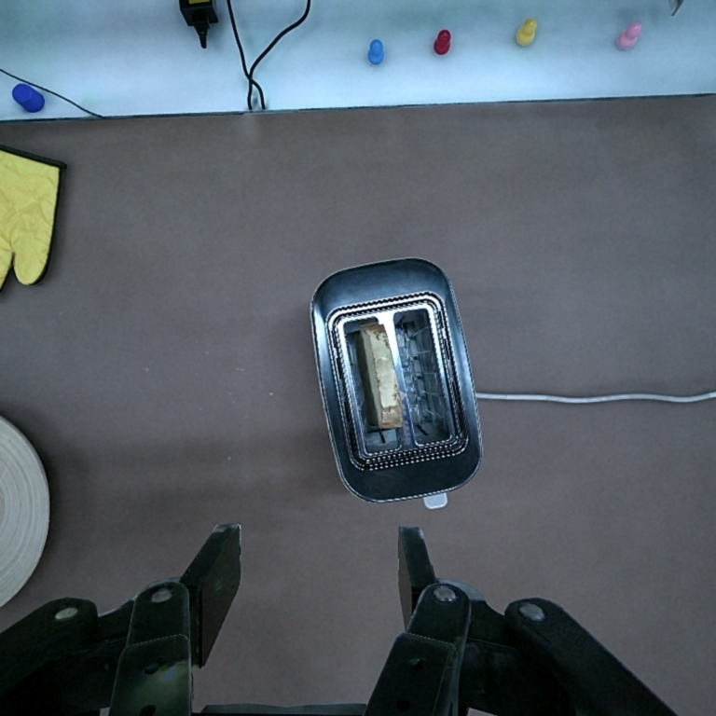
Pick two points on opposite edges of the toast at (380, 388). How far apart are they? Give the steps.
Actual span ≈ 11.1 cm
Edges: (369, 322), (387, 428)
Span in the image = sqrt((387 - 369)^2 + (428 - 322)^2) = 108 px
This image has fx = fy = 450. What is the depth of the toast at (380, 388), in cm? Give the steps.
Depth = focal length * actual span / span in the image = 450 * 11.1 / 108 = 46.2 cm
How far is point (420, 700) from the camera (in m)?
0.071
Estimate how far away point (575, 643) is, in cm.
9.0
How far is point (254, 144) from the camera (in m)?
0.656
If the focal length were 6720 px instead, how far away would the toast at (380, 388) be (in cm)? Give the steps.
Depth = focal length * actual span / span in the image = 6720 * 11.1 / 108 = 690.7 cm
